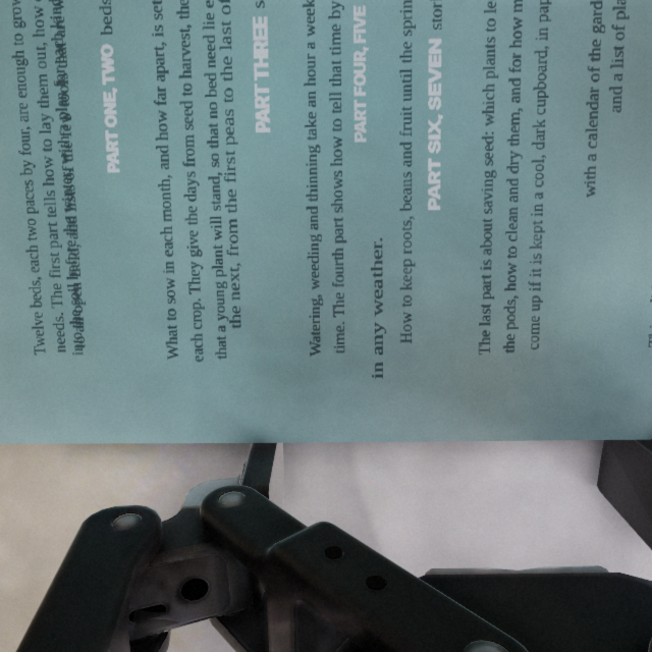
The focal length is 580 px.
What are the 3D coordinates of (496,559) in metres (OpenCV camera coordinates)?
(0.048, 0.066, 0.163)

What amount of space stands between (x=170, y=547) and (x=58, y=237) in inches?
2.90

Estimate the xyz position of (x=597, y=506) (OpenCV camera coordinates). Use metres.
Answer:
(0.075, 0.050, 0.160)

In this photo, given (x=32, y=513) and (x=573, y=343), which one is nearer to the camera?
(x=573, y=343)

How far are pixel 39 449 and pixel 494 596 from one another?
12.4cm

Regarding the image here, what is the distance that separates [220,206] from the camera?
130 mm

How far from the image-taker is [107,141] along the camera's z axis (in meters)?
0.13

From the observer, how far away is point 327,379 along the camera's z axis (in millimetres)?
134

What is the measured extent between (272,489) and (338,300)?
0.04 metres

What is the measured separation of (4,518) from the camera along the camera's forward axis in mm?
172

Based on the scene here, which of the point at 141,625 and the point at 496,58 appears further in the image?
the point at 496,58

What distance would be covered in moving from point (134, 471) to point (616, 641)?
0.399ft

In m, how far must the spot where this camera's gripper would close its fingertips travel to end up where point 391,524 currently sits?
0.03

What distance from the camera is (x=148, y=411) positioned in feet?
0.45

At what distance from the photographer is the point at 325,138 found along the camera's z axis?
0.419 ft

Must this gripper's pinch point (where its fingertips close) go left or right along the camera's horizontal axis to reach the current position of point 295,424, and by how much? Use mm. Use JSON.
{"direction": "left", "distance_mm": 38}

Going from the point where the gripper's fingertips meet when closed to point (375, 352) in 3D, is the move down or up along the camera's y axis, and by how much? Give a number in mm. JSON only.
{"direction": "up", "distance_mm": 25}

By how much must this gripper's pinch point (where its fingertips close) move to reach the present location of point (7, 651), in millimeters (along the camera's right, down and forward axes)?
(-127, 67, 5)

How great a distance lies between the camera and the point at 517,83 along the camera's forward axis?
0.13m

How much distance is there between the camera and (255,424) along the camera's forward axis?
136 millimetres

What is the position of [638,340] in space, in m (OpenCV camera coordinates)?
(0.071, 0.003, 0.132)

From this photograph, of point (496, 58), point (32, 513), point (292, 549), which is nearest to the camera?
point (292, 549)

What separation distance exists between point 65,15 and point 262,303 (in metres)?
0.08

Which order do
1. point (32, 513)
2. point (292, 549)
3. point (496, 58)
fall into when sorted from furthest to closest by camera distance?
point (32, 513), point (496, 58), point (292, 549)

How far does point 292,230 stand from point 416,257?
28 millimetres

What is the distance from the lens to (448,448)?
16.6 centimetres
